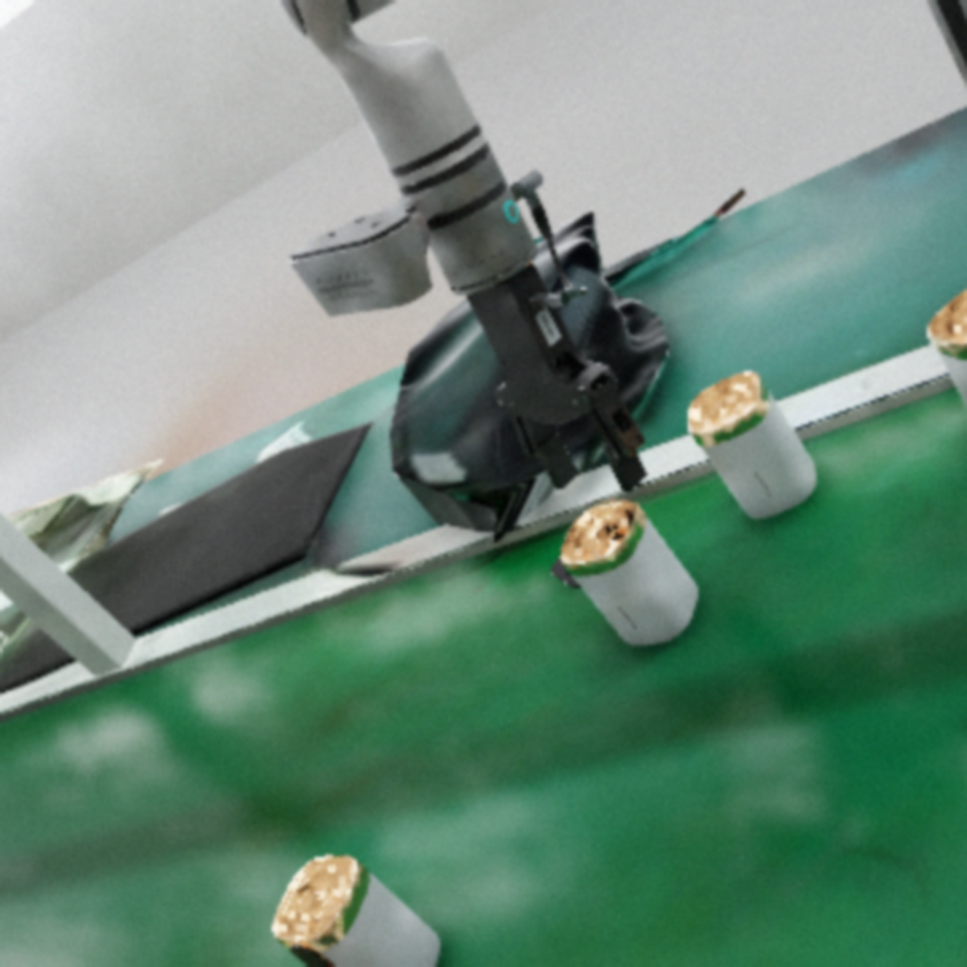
Q1. I'm curious how long the white canister at pixel 756,436 is. Measure in meters. A rough figure will do. Leave out the unit.
A1. 0.09

Q2. Can I get the width of the white canister at pixel 756,436 in meters? A rough figure will do. Leave out the unit.
A2. 0.05

Q3. Give me the depth of the white canister at pixel 756,436. Measure in meters. A rough figure will do. Leave out the unit.
A3. 0.77

